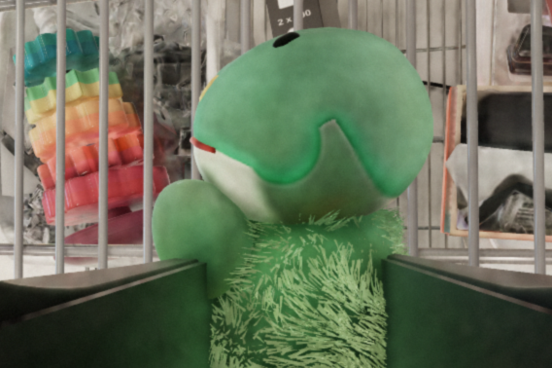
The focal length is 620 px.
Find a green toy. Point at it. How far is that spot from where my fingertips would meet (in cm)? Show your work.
Where the fingertips would meet: pixel (292, 273), depth ~ 10.8 cm
Green toy: pixel (286, 214), depth ~ 8.2 cm
Forward = object depth - fingertip depth = 8.2 - 10.8 = -2.6 cm
Right of the fingertips ~ -0.1 cm
Down from the fingertips ~ -1.1 cm
Distance = sqrt(forward**2 + right**2 + down**2) = sqrt((-2.6)**2 + (-0.1)**2 + (-1.1)**2) = 2.8 cm
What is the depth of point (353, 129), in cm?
7.7
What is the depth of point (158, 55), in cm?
76.5
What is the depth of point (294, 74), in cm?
7.6
